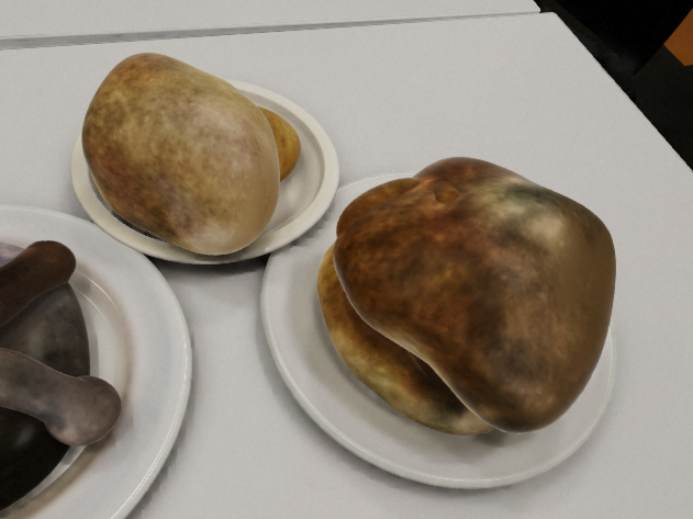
Prompt: How much is the width of the brown bread at (524, 275)? Tell me briefly.
Response: 4.7 inches

Prompt: In the real world, how wide is the golden bread at (186, 140)? Tell me briefly.
Response: 3.7 inches

Prompt: the depth at the brown bread at (524, 275)? Tell me briefly.
Response: The brown bread at (524, 275) sits about 8.5 inches away.

Prompt: Distance of the golden bread at (186, 140) from the lens? Tell me briefly.
Response: Around 10.1 inches.

Prompt: Could you work out the distance between the brown bread at (524, 275) and the golden bread at (186, 140)? Tell me briefly.
Response: roughly 6.1 inches

